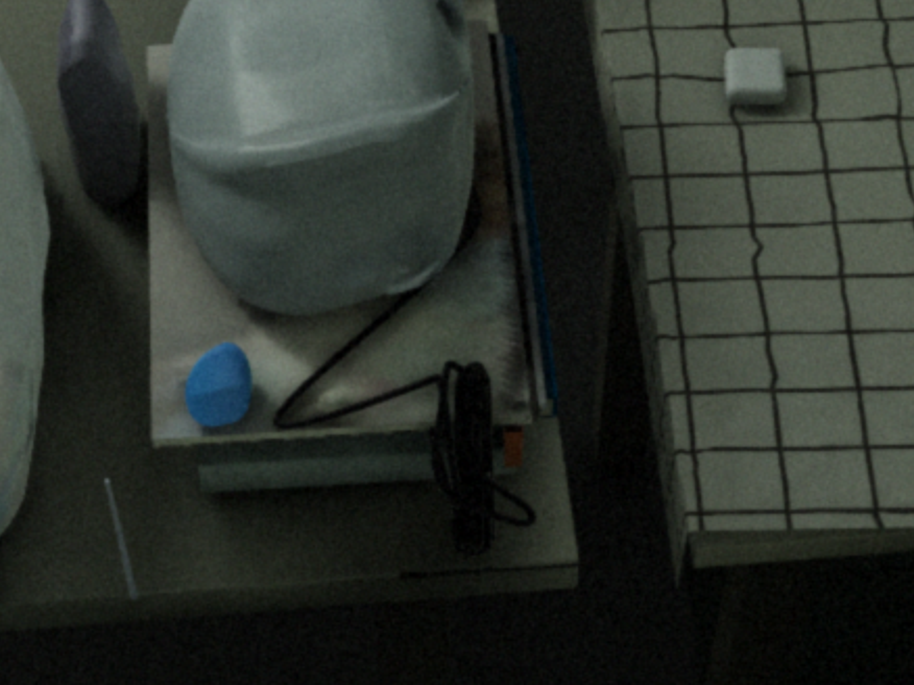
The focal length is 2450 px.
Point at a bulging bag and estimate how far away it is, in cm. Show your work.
Location: (263, 143)
Edges: (169, 133), (473, 85)
Apparent size = √((473 - 169)² + (133 - 85)²) = 308 px
Physical size ≈ 17.7 cm
Depth = focal length × physical size / apparent size = 2450 × 17.7 / 308 = 140.8 cm
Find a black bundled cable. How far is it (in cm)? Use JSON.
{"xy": [470, 454], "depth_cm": 132.7}
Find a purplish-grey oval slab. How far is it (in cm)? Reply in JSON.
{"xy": [82, 80], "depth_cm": 142.5}
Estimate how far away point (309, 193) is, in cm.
132.3
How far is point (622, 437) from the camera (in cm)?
220.0
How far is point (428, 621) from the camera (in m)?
1.493
